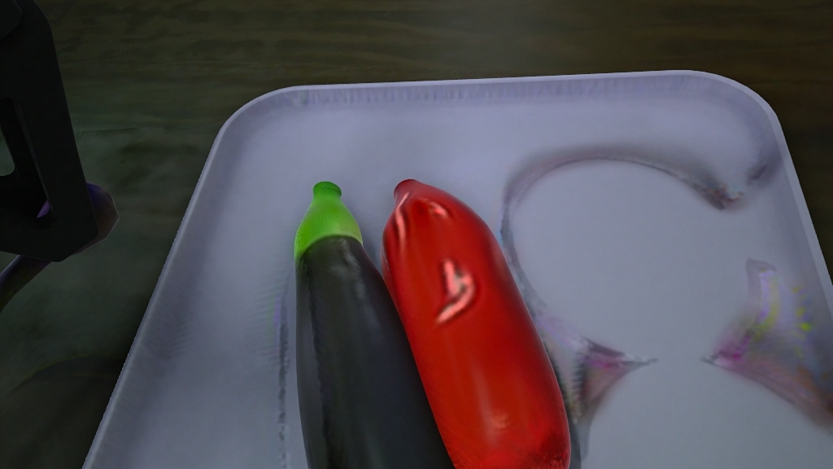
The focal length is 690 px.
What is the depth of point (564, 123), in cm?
28.4
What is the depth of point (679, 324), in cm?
21.9
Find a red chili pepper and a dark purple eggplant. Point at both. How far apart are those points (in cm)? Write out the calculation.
Red chili pepper: at (445, 253), depth ≈ 20.9 cm
Dark purple eggplant: at (362, 390), depth ≈ 18.3 cm
Offset across the image ≈ 4.2 cm
Depth offset = 20.9 - 18.3 = 2.6 cm
Total distance = √(offset across the image² + depth offset²) = √(4.2² + 2.6²) = 4.9 cm
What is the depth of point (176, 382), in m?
0.233
